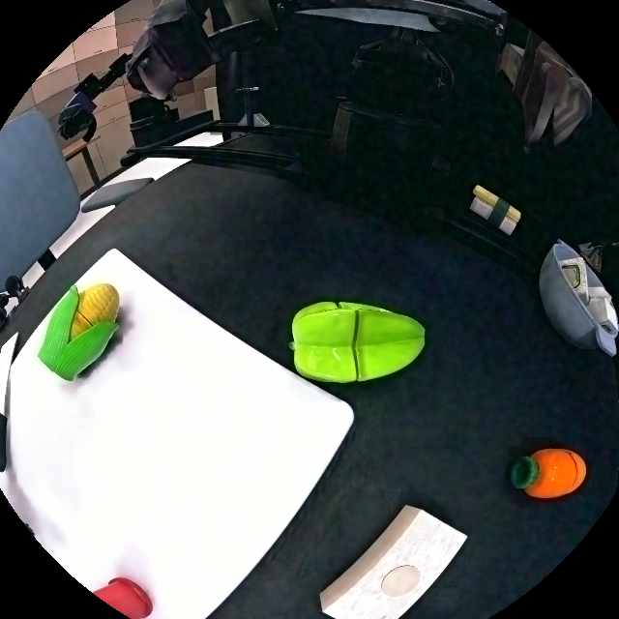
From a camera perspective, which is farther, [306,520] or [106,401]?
[106,401]

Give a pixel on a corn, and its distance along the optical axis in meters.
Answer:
[77, 363], 0.106 meters

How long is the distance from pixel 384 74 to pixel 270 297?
0.261 m

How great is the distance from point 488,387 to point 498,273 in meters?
0.134

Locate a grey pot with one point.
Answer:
(576, 329)

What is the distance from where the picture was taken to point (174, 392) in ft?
0.404

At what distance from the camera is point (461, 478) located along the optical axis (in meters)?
0.102

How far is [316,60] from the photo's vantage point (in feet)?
0.908

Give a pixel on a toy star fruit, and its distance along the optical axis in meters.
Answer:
(386,351), 0.118 meters

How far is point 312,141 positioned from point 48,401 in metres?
0.531

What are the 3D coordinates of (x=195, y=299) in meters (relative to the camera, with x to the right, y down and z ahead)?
(-0.085, -0.008, 0.170)

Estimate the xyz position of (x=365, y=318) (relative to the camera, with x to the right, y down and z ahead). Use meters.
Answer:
(0.025, 0.004, 0.110)

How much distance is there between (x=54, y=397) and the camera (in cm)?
10.5

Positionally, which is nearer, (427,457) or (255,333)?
(427,457)

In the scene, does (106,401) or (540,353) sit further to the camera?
(540,353)

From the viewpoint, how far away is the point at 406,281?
187 mm

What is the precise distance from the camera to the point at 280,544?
8.4cm

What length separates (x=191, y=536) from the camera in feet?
0.252

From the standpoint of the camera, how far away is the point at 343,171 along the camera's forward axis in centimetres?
24.5

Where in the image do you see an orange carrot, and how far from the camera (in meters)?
[529, 477], 0.077 meters

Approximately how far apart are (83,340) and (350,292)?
18.8 cm
